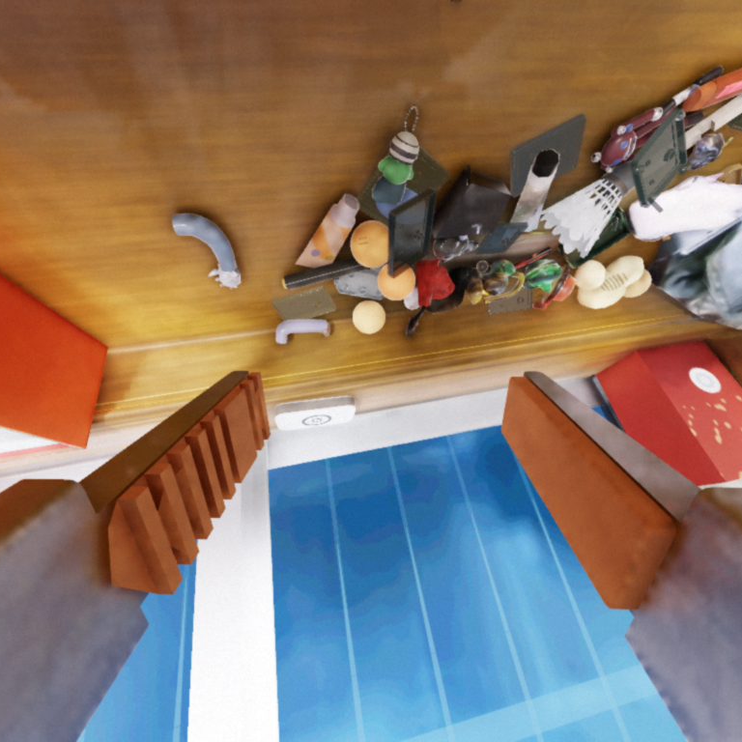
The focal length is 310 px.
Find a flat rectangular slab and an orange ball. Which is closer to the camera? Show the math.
Flat rectangular slab: pixel (324, 304), depth ~ 35.5 cm
Orange ball: pixel (376, 242), depth ~ 25.3 cm
Depths: 25.3 < 35.5
Closer to the camera: orange ball
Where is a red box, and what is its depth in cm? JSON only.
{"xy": [660, 406], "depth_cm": 40.5}
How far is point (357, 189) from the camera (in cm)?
24.4
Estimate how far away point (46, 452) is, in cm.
29.0
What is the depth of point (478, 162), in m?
0.24
